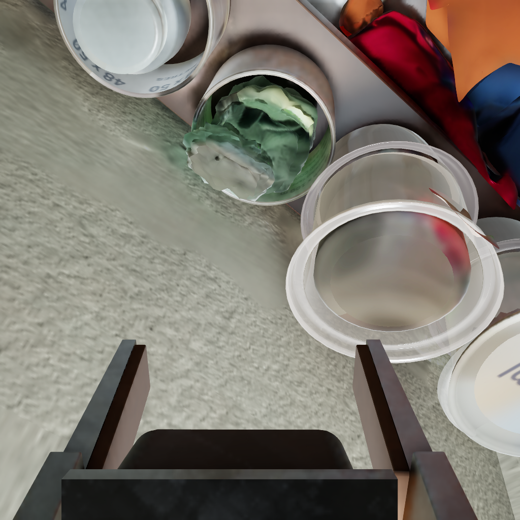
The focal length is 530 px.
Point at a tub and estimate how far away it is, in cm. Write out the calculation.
Position in the image: (370, 233)
Edges: (313, 224), (499, 307)
Apparent size = √((499 - 313)² + (307 - 224)²) = 204 px
Actual size ≈ 10.8 cm
Depth = focal length × actual size / apparent size = 530 × 10.8 / 204 = 28.1 cm
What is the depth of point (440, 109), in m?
0.341
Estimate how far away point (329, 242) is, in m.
0.276
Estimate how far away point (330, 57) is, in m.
0.317
